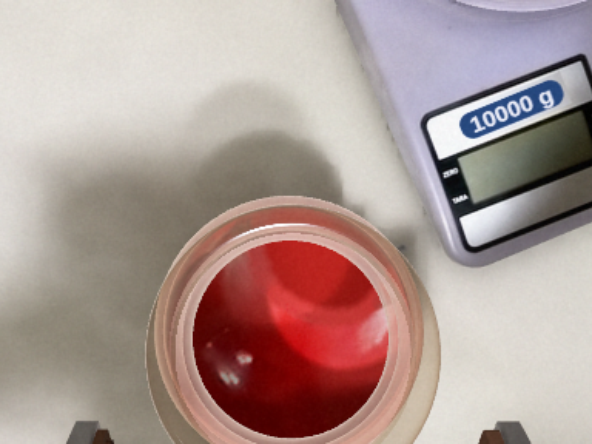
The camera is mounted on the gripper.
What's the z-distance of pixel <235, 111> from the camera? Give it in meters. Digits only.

0.229

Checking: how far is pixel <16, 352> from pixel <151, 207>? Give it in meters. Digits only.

0.082

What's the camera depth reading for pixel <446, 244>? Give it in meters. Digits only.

0.218

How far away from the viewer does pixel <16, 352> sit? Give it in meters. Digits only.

0.217

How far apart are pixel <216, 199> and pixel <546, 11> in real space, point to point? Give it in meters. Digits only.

0.151

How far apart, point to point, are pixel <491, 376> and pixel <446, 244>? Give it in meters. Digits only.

0.059

